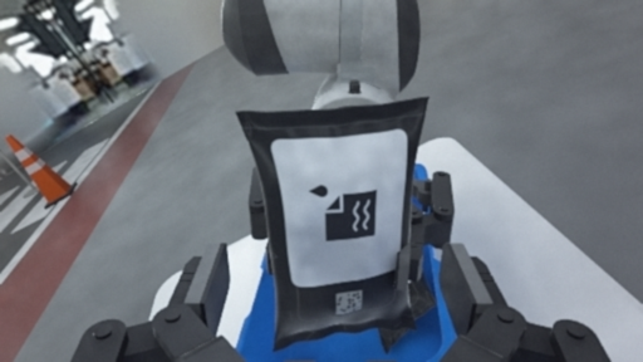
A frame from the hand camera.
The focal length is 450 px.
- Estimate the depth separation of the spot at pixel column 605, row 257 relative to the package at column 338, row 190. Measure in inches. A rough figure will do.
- 48 inches.
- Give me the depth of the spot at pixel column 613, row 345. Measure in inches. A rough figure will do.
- 15 inches.
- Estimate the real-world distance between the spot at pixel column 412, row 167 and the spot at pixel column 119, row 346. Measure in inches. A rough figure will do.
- 6 inches.
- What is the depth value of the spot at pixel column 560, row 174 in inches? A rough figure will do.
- 71 inches.
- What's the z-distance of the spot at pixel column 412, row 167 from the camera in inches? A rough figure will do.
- 9 inches.
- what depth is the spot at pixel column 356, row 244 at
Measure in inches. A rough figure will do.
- 8 inches.
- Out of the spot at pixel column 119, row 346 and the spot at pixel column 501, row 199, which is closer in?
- The spot at pixel column 119, row 346.
